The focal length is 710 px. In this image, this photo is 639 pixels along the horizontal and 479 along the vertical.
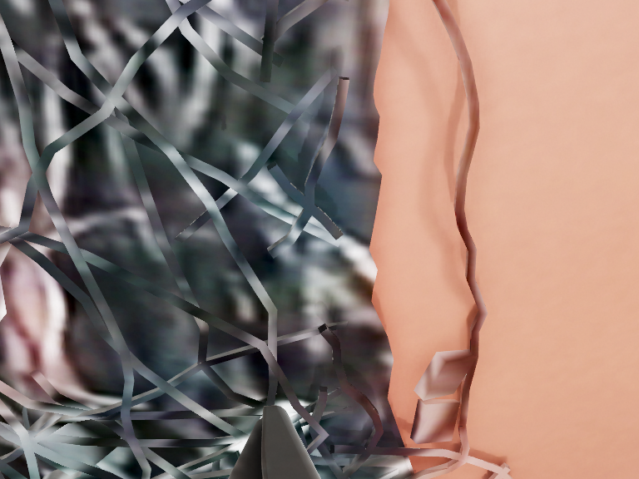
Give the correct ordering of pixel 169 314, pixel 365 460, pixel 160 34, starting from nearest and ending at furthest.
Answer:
pixel 160 34 → pixel 169 314 → pixel 365 460

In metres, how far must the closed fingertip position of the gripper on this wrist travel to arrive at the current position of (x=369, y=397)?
0.023

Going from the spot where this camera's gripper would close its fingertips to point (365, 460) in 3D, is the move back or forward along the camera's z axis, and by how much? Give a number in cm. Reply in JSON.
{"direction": "forward", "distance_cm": 1.8}

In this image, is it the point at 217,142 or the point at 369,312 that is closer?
the point at 217,142

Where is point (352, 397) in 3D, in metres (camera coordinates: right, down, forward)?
(0.006, 0.027, 0.122)

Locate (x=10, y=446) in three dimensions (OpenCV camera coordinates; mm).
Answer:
(-53, 35, 118)

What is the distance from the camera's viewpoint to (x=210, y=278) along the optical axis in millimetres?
106

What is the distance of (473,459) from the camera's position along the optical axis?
14.5 cm

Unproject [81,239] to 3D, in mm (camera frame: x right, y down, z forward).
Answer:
(-34, 0, 99)

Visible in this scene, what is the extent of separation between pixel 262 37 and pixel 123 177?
0.027 metres

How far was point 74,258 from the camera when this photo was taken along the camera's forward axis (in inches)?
3.60

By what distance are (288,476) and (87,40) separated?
58 mm

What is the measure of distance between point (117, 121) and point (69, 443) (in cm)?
5.4

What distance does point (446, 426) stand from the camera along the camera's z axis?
0.137m

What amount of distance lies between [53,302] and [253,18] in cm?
5.1

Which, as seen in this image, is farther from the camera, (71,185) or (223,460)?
(223,460)

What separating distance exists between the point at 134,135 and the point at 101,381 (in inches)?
1.78

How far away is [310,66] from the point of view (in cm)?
9.4

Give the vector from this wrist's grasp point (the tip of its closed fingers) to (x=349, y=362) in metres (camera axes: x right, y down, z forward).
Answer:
(0.013, -0.011, 0.008)

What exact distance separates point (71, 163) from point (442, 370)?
72 millimetres

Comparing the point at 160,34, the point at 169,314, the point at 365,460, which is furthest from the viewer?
the point at 365,460

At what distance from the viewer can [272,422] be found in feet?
0.330

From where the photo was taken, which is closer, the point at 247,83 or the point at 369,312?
the point at 247,83

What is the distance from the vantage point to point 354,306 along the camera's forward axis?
0.116 m

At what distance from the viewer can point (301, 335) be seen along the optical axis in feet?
0.371

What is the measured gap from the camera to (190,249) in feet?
0.337
